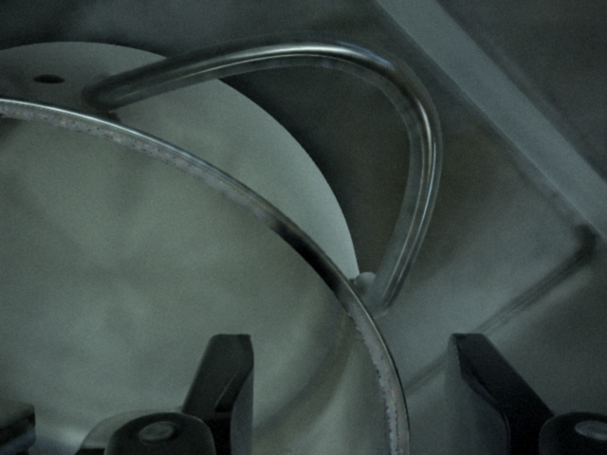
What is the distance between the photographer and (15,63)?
0.396 ft

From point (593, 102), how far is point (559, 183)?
2.54 inches

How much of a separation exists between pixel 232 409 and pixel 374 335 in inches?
1.07

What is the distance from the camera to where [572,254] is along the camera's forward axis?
17.3 centimetres

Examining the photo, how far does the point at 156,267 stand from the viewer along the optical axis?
0.175m

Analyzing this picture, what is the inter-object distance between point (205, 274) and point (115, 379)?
42mm

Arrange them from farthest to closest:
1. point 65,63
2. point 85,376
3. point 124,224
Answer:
point 85,376
point 124,224
point 65,63

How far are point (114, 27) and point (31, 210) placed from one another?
1.91 inches

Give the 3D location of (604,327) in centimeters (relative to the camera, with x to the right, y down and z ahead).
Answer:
(6.7, 2.2, 15.8)

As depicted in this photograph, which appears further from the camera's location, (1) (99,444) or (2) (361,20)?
(2) (361,20)

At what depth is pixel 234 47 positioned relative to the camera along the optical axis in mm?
93

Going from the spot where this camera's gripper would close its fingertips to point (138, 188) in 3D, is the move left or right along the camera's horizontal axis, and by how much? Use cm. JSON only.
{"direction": "left", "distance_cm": 4.6}

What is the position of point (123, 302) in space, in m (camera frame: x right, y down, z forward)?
(-0.045, 0.019, 0.179)

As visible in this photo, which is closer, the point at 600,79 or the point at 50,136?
the point at 600,79

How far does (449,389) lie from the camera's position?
0.392 ft

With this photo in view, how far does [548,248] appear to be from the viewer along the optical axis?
0.567 feet

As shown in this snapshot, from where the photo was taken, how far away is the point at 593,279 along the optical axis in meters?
0.168

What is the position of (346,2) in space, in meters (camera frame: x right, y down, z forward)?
(0.009, -0.047, 0.147)

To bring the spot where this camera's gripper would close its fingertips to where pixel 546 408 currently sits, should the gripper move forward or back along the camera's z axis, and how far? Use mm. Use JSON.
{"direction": "back", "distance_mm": 35}

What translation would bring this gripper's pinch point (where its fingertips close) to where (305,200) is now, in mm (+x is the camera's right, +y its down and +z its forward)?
(-8, -32, -2)

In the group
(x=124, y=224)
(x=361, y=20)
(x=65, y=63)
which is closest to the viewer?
(x=65, y=63)

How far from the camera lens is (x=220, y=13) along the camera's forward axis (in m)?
0.148

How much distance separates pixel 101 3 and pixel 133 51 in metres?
0.017

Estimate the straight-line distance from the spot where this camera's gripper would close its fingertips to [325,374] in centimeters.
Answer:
5.7

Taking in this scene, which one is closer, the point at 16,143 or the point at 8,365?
the point at 16,143

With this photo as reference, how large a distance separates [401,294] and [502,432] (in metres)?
0.090

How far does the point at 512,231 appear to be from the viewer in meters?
0.171
